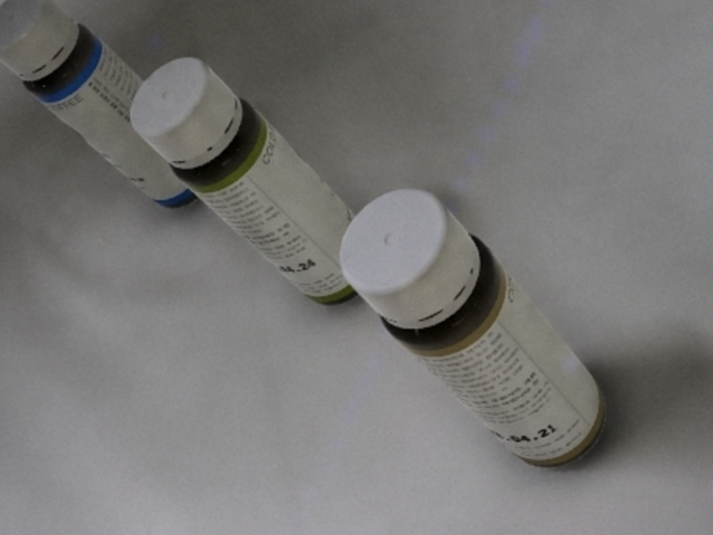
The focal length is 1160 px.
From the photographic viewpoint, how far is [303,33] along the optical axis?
37.2cm

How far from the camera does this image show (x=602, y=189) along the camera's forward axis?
282 millimetres

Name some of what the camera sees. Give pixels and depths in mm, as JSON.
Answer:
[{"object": "white bottle", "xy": [489, 343], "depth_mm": 210}]

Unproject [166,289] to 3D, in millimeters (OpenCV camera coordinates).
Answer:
(-56, 6, 342)

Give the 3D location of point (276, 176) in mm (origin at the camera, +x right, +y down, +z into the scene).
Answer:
(-18, -21, 267)

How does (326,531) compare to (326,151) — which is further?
(326,151)

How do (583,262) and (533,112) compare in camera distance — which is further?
(533,112)

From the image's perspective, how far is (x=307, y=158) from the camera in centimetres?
34.0

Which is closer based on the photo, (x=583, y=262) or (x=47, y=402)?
(x=583, y=262)

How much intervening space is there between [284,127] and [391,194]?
0.153 metres

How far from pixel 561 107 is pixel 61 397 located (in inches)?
6.50

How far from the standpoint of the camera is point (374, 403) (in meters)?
0.284

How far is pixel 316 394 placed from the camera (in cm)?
29.4

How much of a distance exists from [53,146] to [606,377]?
0.233 metres

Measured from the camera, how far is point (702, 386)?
0.244 m

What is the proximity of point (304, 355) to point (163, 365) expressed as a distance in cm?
4.7

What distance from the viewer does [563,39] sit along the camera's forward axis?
31.3cm

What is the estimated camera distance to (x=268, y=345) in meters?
0.311
